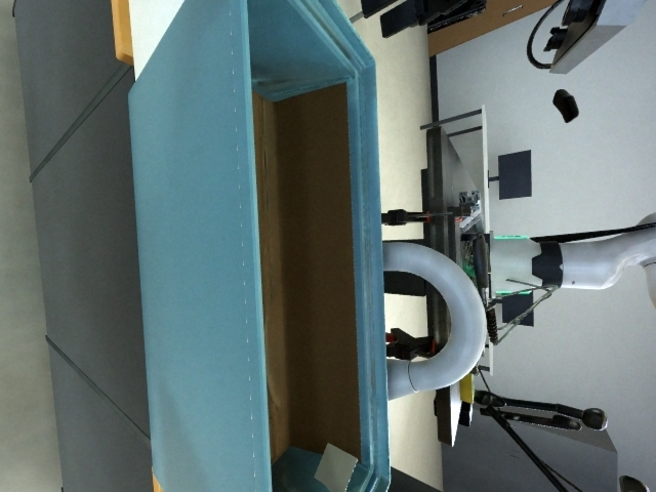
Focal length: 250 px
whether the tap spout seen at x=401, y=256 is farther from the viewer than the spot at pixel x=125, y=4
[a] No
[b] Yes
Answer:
[a] No
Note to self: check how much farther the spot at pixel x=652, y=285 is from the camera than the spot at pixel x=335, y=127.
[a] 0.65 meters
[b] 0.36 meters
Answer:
[b] 0.36 meters
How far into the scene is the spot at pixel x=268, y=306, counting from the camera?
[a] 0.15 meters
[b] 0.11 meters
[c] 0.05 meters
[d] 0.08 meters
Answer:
[a] 0.15 meters
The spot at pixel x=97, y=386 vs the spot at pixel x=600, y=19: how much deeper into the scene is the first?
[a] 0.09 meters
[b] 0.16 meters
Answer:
[b] 0.16 meters
